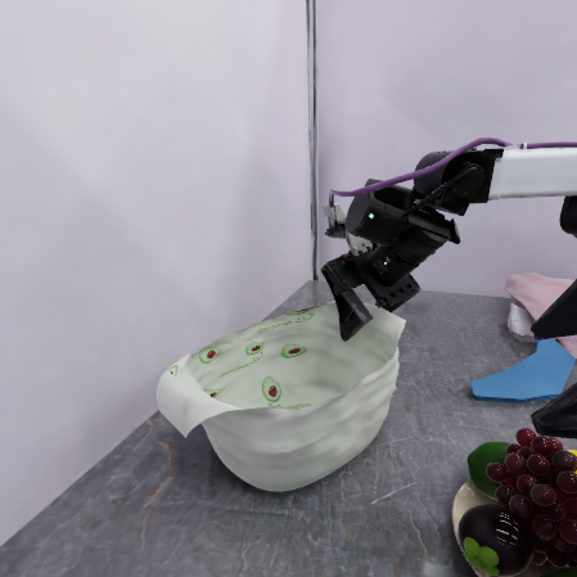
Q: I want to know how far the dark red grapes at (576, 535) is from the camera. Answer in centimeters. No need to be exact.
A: 34cm.
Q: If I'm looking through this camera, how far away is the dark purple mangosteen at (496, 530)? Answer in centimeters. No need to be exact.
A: 36cm.
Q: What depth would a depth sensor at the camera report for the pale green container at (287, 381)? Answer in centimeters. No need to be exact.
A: 70cm.
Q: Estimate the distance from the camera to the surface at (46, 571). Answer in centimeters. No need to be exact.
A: 40cm.
